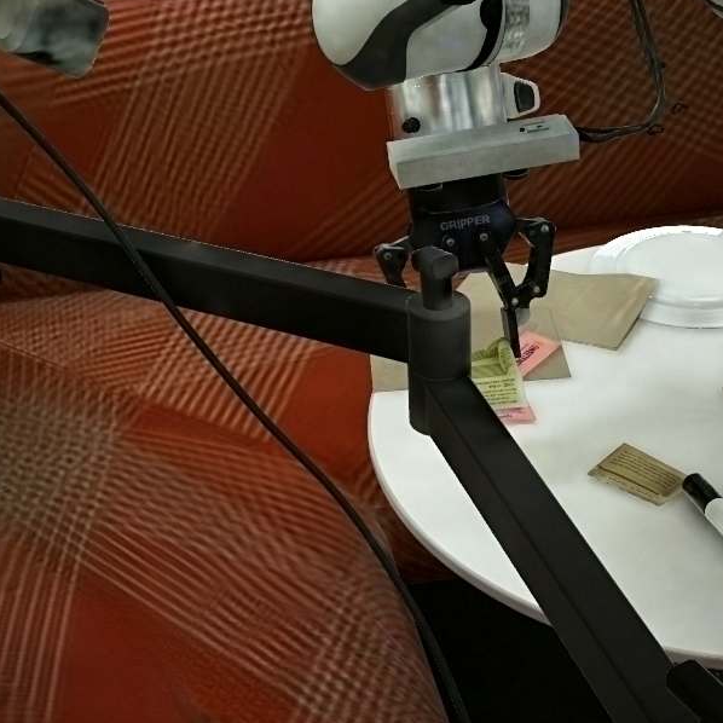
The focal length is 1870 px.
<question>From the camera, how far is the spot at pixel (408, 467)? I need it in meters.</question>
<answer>approx. 1.45 m</answer>
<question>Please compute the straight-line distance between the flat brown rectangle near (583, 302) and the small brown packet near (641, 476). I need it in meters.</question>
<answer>approx. 0.27 m</answer>
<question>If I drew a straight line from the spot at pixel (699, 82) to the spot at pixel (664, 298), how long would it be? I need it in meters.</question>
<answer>approx. 0.75 m</answer>
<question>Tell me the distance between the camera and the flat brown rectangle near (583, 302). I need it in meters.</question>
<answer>approx. 1.64 m</answer>
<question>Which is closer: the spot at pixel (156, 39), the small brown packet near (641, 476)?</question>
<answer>the small brown packet near (641, 476)</answer>
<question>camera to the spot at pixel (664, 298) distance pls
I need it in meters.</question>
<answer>approx. 1.63 m</answer>
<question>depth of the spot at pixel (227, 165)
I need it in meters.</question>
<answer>approx. 2.22 m</answer>
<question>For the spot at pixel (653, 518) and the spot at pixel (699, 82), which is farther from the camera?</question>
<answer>the spot at pixel (699, 82)</answer>
